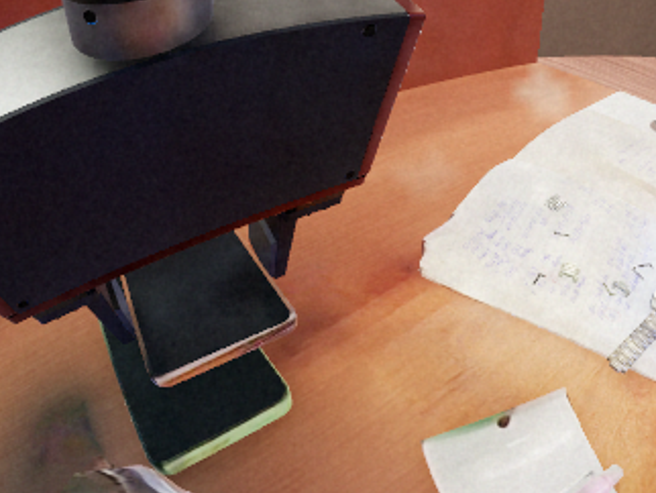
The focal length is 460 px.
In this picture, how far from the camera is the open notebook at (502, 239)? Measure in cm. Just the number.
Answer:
29.9
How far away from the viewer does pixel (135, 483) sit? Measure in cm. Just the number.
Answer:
16.6
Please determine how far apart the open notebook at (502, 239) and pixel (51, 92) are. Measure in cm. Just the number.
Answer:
28.0
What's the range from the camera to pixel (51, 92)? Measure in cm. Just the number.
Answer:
8.6
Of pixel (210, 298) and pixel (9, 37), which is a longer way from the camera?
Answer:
pixel (210, 298)
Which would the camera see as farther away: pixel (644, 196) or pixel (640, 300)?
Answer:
pixel (644, 196)
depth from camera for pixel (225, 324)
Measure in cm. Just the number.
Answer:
21.1
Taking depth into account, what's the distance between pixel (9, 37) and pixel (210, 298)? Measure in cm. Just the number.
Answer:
15.7
